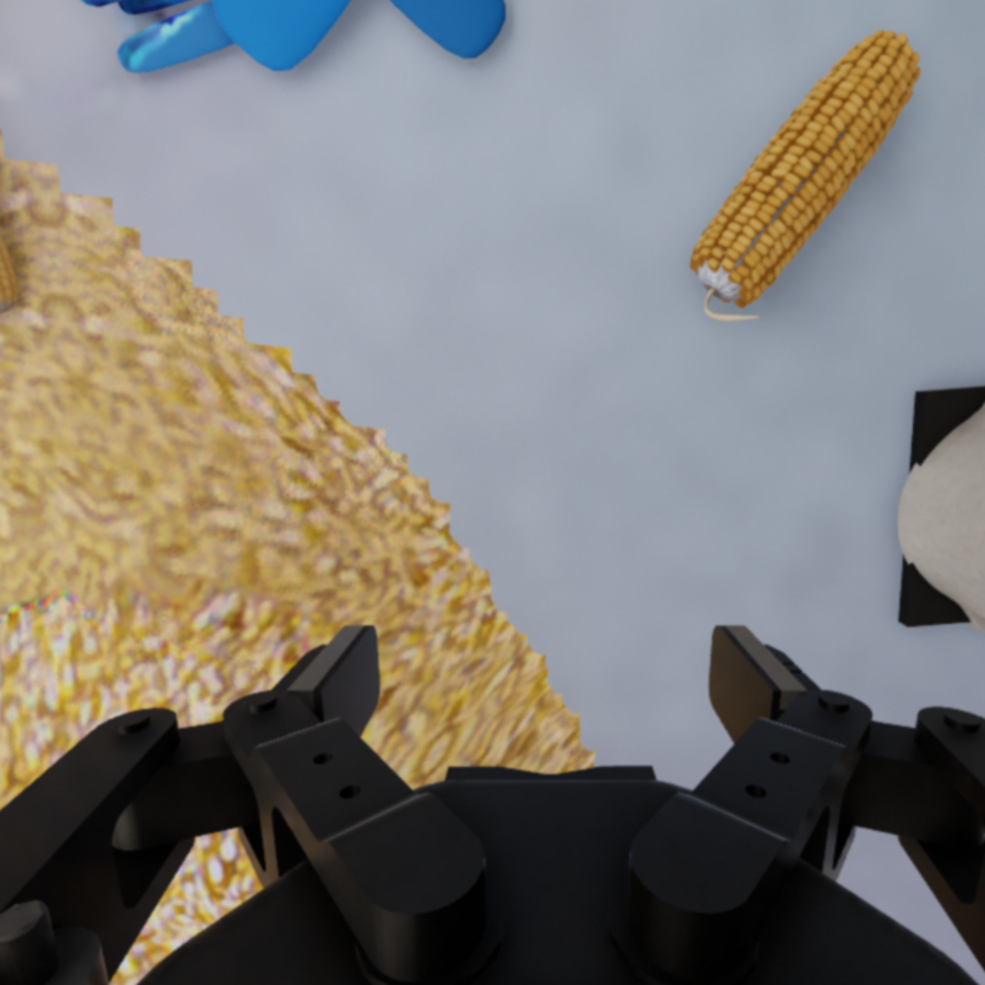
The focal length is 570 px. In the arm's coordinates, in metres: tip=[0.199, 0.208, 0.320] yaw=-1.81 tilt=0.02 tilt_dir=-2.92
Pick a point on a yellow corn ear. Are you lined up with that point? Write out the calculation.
Yellow corn ear: pixel (756, 226)
Going straight down, the gripper lands at: (536, 493)
Gap right in the image ~ 0.123 m
Gap up in the image ~ 0.161 m
Image right, in the arm's axes = (cos(yaw), sin(yaw)) = (cos(-1.81), sin(-1.81)) = (-0.237, -0.972)
Image up, in the arm's axes = (-sin(yaw), cos(yaw)) = (0.972, -0.237)
Move = gap right * image right + gap up * image up = 0.123 * (-0.237, -0.972) + 0.161 * (0.972, -0.237) = (0.127, -0.158) m
Target = tip + move = (0.199, 0.208) + (0.127, -0.158) = (0.326, 0.050) m
Length of the move = sqrt(0.127**2 + (-0.158)**2) = 0.203 m
Lined up (within 0.02 m)? 0.203 >= 0.02, so no
